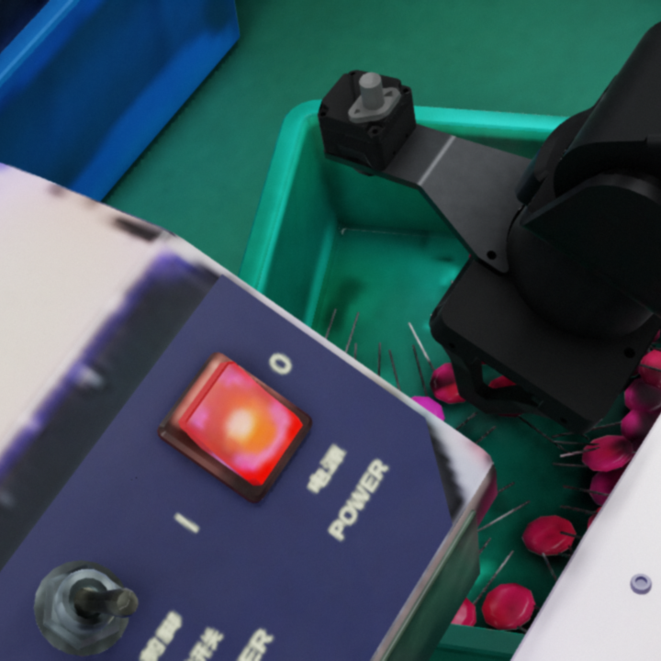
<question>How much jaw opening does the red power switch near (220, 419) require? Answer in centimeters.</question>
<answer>2.2 cm</answer>
